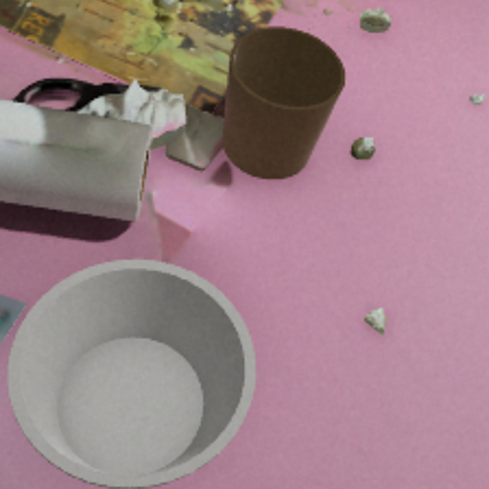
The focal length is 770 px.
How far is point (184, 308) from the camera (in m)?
0.468
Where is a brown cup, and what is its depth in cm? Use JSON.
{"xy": [284, 75], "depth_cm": 60.2}
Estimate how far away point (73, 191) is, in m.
0.496
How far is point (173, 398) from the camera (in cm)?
46.8
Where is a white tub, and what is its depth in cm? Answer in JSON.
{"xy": [84, 367], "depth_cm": 46.8}
